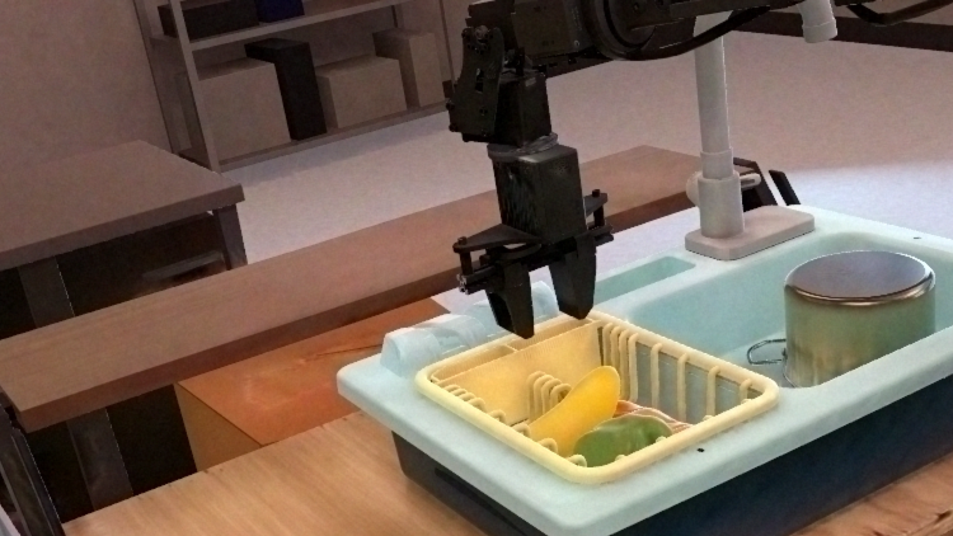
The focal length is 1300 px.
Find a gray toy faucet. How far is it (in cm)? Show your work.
Location: (724, 188)
Endpoints: (696, 84), (736, 235)
Apparent span = sqrt((736 - 696)**2 + (235 - 84)**2) = 156 px
Physical span ~ 10.6 cm
Distance from the camera = focal length * physical span / apparent span = 1300 * 10.6 / 156 = 88.3 cm
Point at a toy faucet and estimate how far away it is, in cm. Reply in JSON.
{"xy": [785, 226], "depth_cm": 89.3}
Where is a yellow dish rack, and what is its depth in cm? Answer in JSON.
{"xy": [563, 351], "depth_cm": 78.3}
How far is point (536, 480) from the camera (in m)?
0.634
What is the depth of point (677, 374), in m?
0.731
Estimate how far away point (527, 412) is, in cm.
76.9
